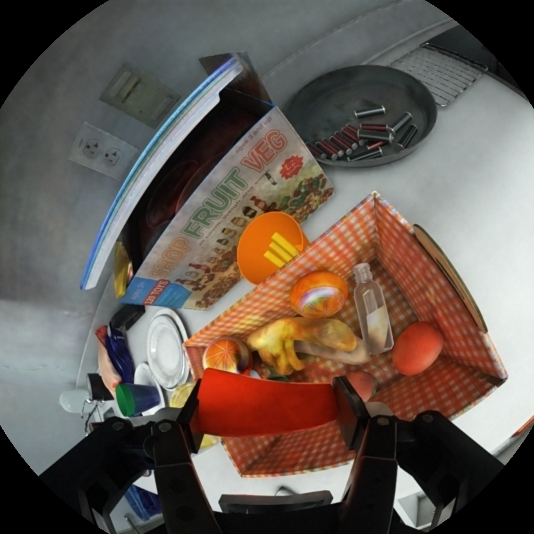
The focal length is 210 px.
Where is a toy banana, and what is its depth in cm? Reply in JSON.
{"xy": [281, 339], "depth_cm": 20.6}
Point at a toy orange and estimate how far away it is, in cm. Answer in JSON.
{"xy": [310, 296], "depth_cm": 17.6}
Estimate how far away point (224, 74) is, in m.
0.102
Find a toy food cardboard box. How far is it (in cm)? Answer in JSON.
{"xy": [177, 195], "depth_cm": 24.5}
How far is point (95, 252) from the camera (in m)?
0.163
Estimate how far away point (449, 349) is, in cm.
13.3
